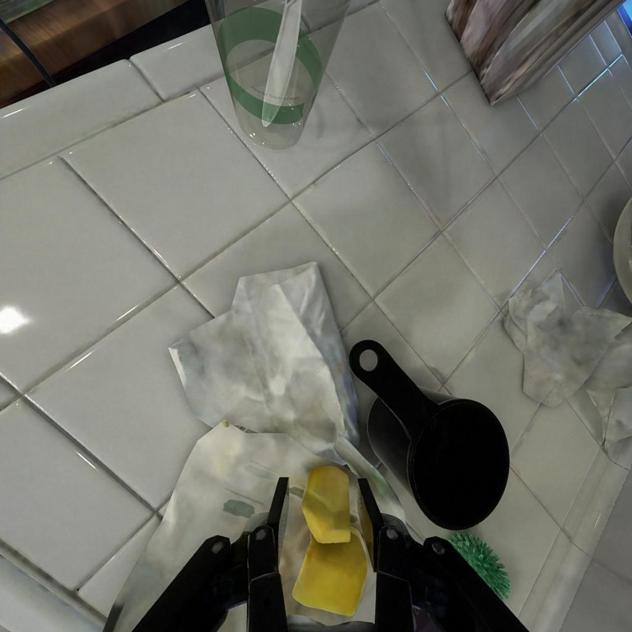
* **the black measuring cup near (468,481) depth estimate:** 14.8 cm
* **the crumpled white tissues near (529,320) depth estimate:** 23.0 cm
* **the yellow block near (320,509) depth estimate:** 12.6 cm
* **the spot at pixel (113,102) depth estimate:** 14.8 cm
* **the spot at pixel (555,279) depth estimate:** 21.4 cm
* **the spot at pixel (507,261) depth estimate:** 23.5 cm
